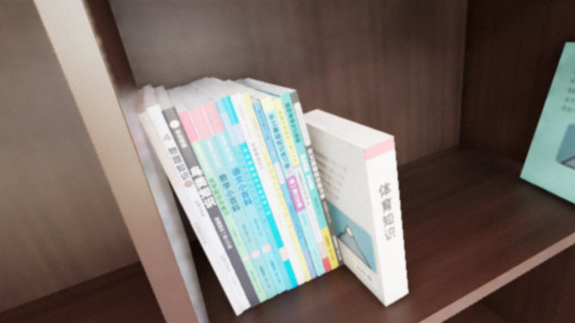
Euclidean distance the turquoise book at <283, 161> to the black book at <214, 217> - 8.8 centimeters
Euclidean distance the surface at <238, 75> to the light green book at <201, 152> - 20.3 centimeters
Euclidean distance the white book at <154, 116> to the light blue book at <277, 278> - 22.6 centimeters
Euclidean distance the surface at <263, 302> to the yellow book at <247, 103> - 23.2 centimeters
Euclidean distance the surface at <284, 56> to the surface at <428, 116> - 32.7 centimeters
